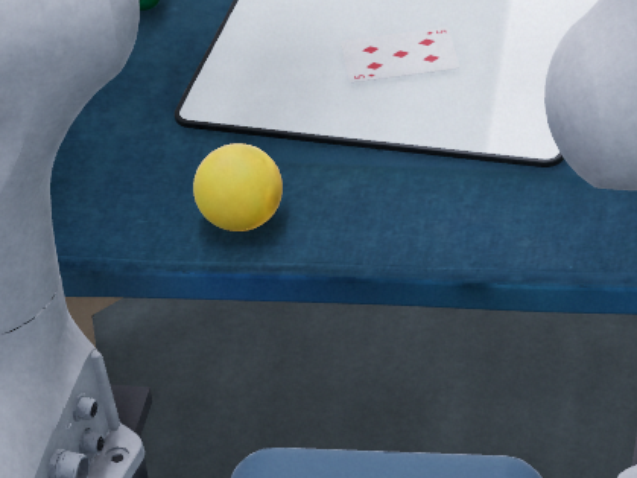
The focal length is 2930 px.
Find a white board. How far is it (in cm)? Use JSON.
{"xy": [251, 89], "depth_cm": 224.0}
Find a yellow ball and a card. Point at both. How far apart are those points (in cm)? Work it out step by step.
Yellow ball: at (245, 197), depth ≈ 207.5 cm
Card: at (361, 60), depth ≈ 225.9 cm
Offset in the image plane ≈ 13.0 cm
Depth offset = 225.9 - 207.5 = 18.4 cm
Distance = sqrt(offset in the image plane^2 + depth offset^2) = sqrt(13.0^2 + 18.4^2) = 22.5 cm
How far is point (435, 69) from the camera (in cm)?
224.6
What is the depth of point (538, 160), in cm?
215.4
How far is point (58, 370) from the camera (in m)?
1.85
